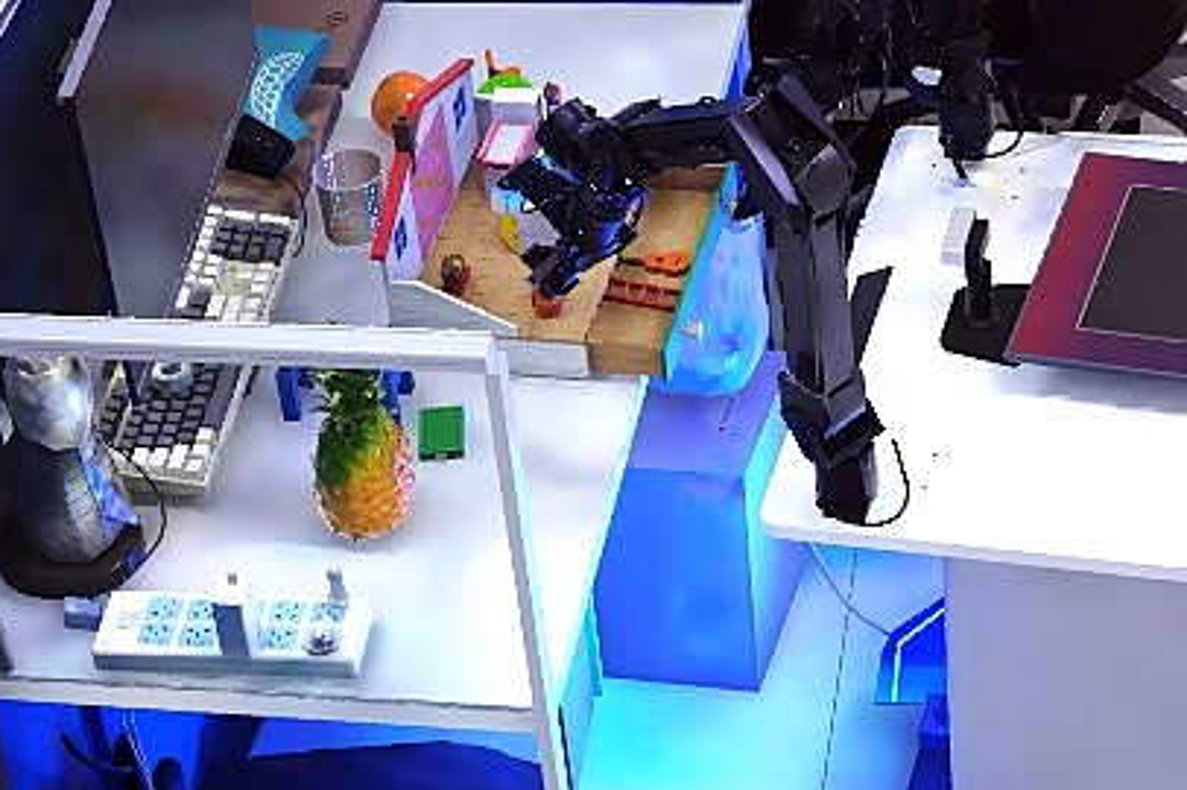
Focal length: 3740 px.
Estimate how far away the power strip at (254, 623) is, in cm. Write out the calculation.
True span: about 26.4 cm
Endpoints: (103, 623), (371, 623)
Apparent span = 371 - 103 = 268 px
Distance from the camera = focal length * true span / apparent span = 3740 * 26.4 / 268 = 368.4 cm
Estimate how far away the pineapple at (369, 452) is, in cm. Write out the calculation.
True span: about 9.7 cm
Endpoints: (310, 457), (408, 449)
Apparent span = sqrt((408 - 310)^2 + (457 - 449)^2) = 98 px
Distance from the camera = focal length * true span / apparent span = 3740 * 9.7 / 98 = 370.2 cm
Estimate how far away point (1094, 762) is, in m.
3.94
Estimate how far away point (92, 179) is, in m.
3.48
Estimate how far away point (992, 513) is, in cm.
363.5
